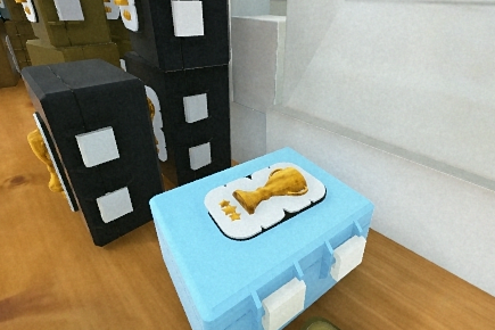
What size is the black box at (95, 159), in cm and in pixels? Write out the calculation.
Real size ~ 13.9 cm
Edge pixels: (76, 61), (111, 242)
Size in pixels = sqrt((111 - 76)**2 + (242 - 61)**2) = 184 px
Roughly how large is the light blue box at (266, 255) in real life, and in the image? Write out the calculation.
Real size ~ 11.8 cm
Edge pixels: (177, 292), (373, 212)
Size in pixels = sqrt((373 - 177)**2 + (292 - 212)**2) = 212 px
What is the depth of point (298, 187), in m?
0.169
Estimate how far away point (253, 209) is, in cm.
15.2
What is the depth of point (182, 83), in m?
0.220
